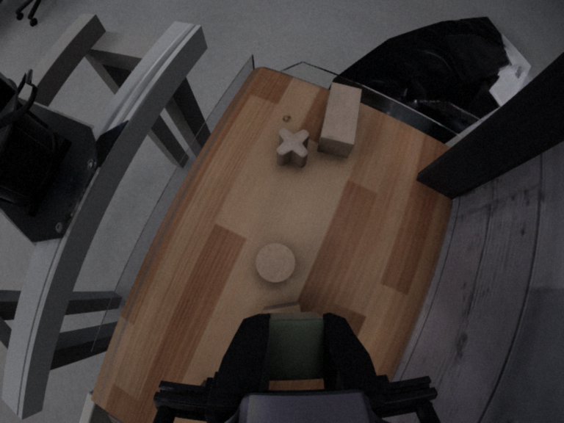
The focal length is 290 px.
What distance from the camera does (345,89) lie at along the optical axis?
0.778 feet

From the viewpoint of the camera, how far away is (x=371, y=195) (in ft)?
0.801

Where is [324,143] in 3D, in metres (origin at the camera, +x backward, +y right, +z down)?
(-0.235, 0.036, -0.057)

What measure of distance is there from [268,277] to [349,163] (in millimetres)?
124

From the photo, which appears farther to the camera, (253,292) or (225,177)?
(225,177)

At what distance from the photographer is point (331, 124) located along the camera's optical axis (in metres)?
0.229

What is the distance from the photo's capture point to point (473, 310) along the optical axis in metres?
0.149

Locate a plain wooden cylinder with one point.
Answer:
(280, 264)

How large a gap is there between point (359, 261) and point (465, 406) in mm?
143

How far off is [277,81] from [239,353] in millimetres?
254

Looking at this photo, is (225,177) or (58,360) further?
(58,360)

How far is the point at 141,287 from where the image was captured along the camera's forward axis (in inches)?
8.85

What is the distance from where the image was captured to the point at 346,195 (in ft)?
0.800

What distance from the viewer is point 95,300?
0.599 m

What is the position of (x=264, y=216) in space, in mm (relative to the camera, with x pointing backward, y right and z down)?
(-240, -15, 4)

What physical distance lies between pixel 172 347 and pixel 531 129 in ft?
0.996

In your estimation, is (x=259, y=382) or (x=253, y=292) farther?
(x=253, y=292)

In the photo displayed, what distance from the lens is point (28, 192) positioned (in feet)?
0.633
